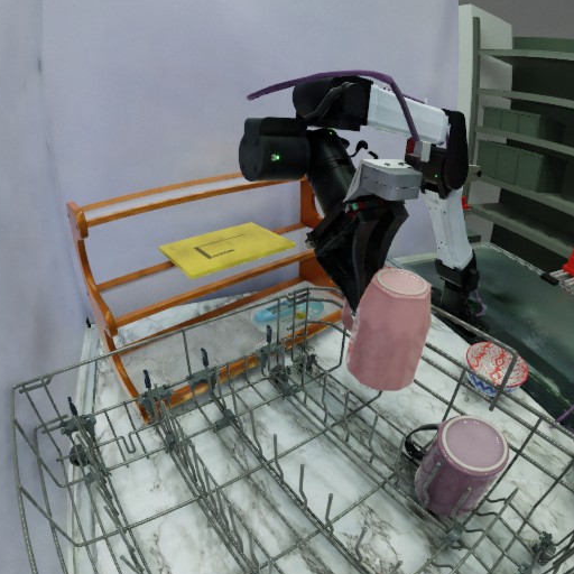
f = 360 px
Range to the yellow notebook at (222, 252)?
63.0 centimeters

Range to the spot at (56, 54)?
49.8 centimeters

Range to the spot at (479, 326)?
68.9 centimeters

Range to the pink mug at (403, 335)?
33.0 centimeters

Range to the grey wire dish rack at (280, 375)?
54.6 centimeters

